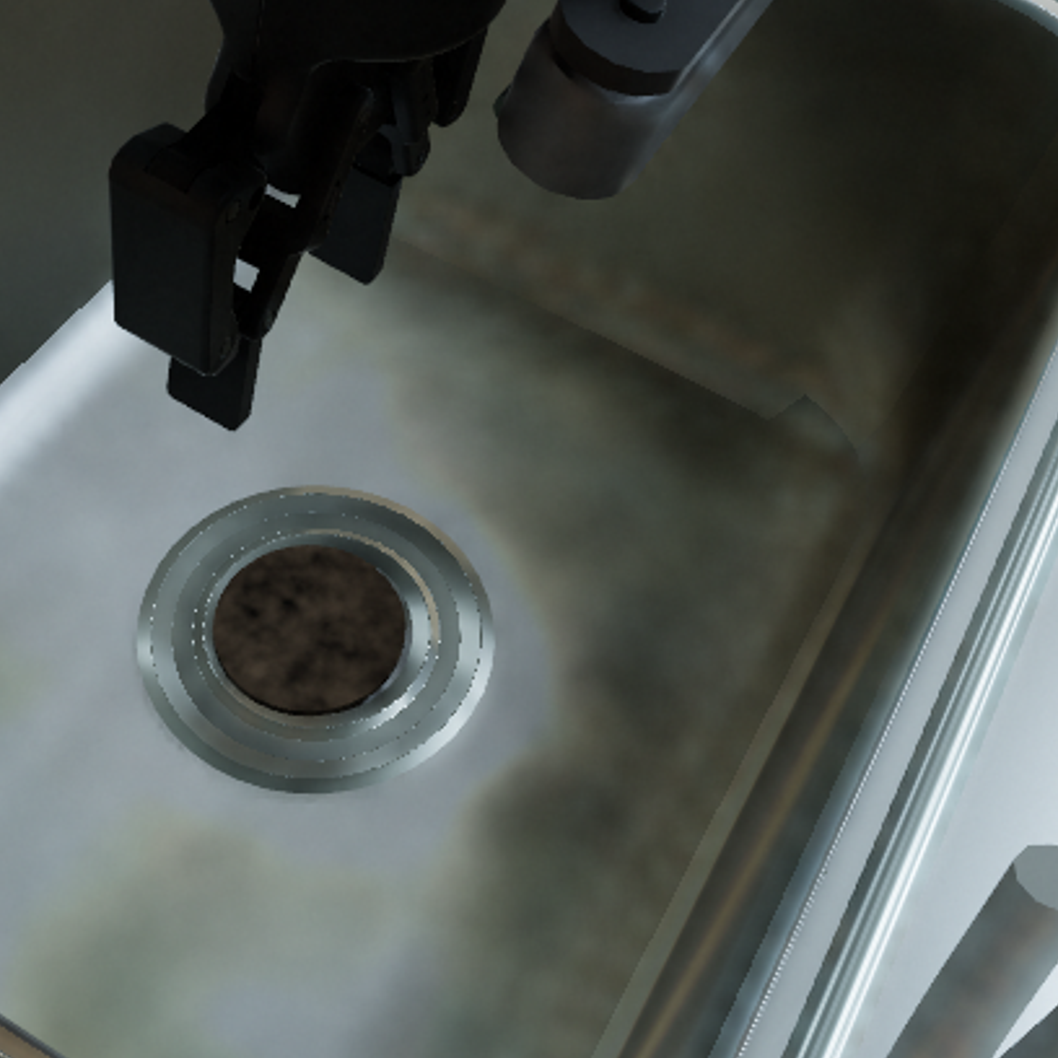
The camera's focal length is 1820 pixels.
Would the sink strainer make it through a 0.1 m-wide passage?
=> Yes
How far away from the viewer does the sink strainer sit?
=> ~0.533 m
